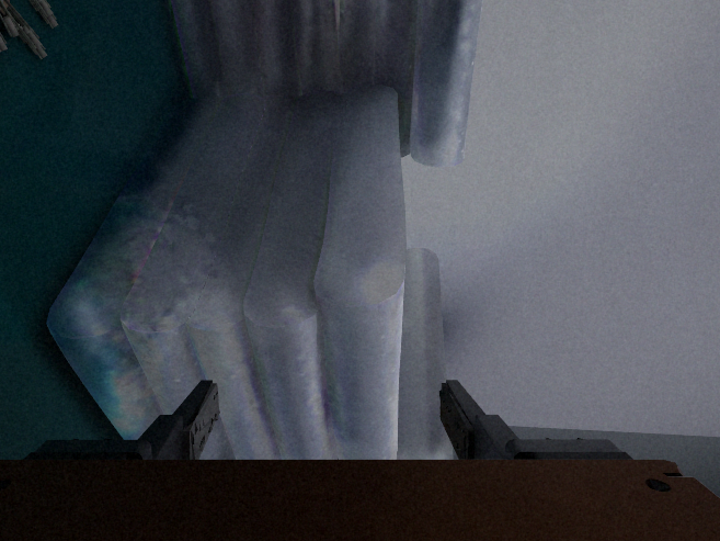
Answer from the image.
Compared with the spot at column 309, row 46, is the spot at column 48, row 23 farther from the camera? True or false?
false
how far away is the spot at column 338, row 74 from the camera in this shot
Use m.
0.504 m
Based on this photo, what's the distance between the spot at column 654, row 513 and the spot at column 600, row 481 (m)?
0.011 m
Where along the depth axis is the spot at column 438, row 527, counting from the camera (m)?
0.093 m
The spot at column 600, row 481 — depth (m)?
0.110 m
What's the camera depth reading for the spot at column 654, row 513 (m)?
0.100 m
